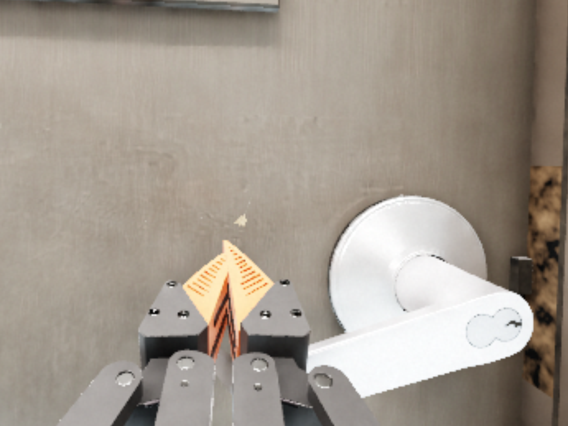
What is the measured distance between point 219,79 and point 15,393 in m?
0.190

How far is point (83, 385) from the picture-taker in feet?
0.699

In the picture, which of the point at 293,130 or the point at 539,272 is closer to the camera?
the point at 293,130

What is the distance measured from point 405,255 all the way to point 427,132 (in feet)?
0.227

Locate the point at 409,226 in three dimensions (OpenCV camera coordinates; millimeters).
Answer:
(63, 5, 237)

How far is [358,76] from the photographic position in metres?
0.231

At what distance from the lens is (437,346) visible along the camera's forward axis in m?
0.180

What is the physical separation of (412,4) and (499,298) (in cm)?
15.5

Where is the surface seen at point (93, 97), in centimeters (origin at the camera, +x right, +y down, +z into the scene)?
(-9.6, -5.8, 19.6)

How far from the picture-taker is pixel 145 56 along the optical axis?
200 millimetres

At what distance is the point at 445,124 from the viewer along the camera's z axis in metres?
0.248

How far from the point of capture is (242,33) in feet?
0.694

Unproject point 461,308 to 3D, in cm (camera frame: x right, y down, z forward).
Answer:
(6.6, 3.5, 18.1)

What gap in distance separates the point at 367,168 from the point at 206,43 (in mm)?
109

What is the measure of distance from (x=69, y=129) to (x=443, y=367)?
19.5 cm

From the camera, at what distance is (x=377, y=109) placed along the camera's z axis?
0.775 feet

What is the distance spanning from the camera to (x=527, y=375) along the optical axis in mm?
278

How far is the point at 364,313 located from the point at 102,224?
0.143 meters

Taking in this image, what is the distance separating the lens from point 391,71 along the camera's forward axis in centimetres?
23.5
